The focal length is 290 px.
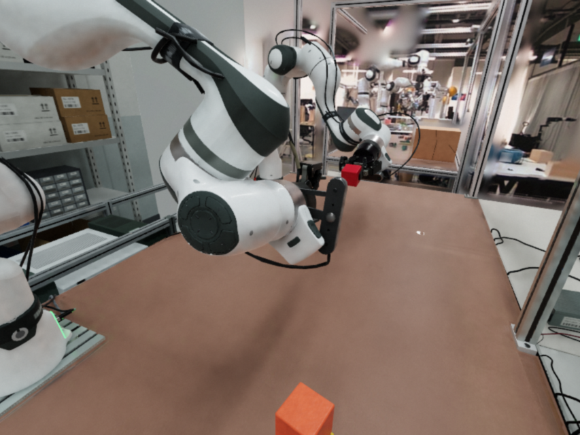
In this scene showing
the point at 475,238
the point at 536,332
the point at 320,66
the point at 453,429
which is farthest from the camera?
the point at 475,238

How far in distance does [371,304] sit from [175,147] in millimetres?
667

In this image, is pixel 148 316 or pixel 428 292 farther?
pixel 428 292

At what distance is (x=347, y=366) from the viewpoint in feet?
2.035

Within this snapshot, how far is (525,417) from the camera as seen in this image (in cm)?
51.3

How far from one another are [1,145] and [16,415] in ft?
5.208

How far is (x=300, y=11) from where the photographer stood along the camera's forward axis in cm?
168.6

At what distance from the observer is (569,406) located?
0.535 metres

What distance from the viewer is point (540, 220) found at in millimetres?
1364

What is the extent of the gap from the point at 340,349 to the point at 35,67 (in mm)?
2043

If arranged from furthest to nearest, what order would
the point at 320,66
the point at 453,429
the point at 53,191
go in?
the point at 53,191
the point at 320,66
the point at 453,429

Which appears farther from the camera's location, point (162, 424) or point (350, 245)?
point (350, 245)

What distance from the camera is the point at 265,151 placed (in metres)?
0.345

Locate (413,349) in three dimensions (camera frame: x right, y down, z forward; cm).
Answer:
(29.0, 30.6, 66.0)

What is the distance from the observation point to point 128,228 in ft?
5.253

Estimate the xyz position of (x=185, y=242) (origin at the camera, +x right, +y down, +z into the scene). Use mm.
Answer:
(-386, 96, 1124)

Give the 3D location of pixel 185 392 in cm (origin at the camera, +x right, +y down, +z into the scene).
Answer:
(-19.9, 33.8, 57.6)

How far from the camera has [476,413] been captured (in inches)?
20.56

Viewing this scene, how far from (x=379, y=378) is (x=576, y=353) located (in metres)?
0.494

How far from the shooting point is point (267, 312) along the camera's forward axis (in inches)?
30.58

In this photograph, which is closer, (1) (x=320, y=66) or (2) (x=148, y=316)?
(2) (x=148, y=316)

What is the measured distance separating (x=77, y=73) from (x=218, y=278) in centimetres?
169.2

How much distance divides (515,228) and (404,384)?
3.657 ft
